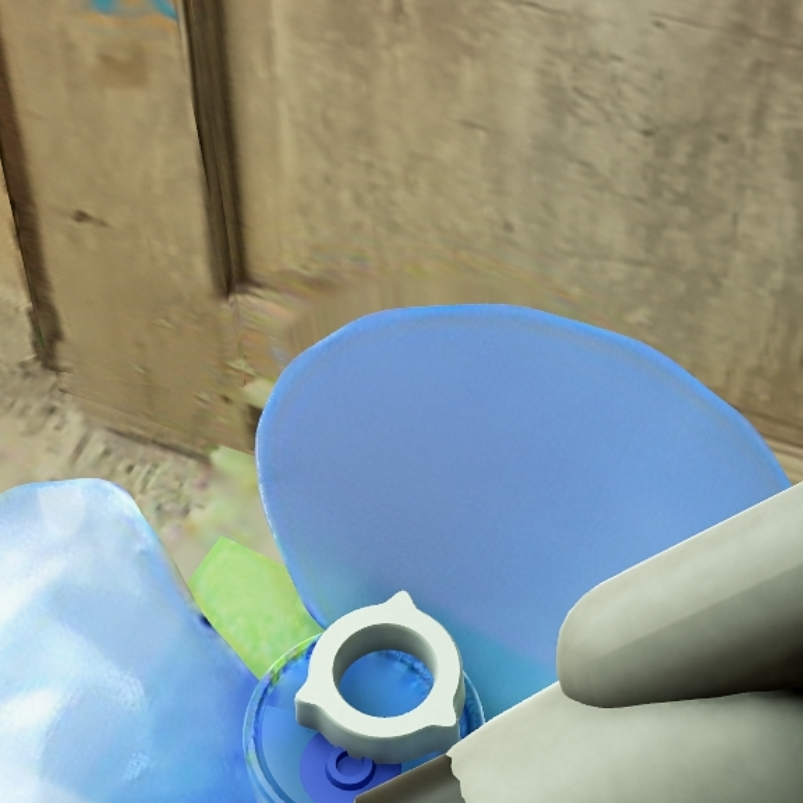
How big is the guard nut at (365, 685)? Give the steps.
Actual span ≈ 5.3 cm
Edge pixels: (295, 702), (462, 662)
Span in pixels = √((462 − 295)² + (702 − 662)²) = 172 px
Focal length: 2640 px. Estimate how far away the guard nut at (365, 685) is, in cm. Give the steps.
Depth = focal length × actual span / span in pixels = 2640 × 5.3 / 172 = 81.3 cm
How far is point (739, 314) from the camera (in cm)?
131.9
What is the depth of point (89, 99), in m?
1.392
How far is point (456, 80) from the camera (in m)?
1.256
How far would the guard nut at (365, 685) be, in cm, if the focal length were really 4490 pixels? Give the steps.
Depth = focal length × actual span / span in pixels = 4490 × 5.3 / 172 = 138.4 cm
